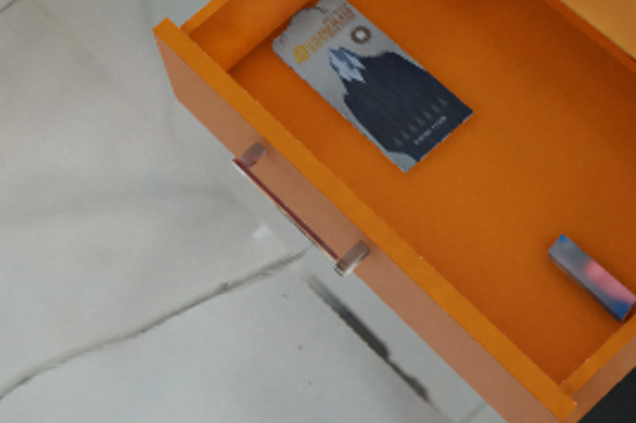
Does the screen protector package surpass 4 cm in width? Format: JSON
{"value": true}
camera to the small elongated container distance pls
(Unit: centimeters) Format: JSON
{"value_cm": 111.1}
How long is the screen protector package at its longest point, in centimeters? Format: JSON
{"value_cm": 16.3}
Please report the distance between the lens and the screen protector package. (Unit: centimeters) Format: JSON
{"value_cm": 122.2}
